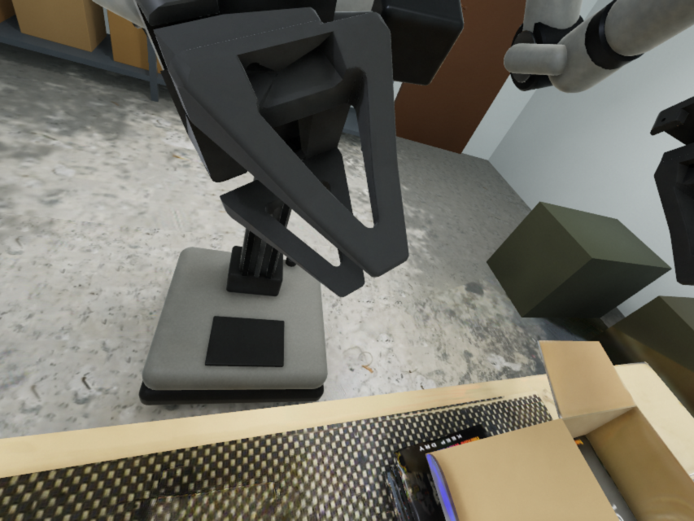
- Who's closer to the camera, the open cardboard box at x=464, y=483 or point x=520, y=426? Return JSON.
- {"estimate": "open cardboard box at x=464, y=483"}
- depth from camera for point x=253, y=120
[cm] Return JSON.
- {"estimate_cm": 9.1}
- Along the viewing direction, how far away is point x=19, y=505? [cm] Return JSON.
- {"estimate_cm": 19.2}
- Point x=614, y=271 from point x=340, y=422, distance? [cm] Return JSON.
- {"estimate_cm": 187.8}
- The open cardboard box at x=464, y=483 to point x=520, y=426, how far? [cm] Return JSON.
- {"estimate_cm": 16.9}
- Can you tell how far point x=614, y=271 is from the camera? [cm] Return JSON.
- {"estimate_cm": 156.2}
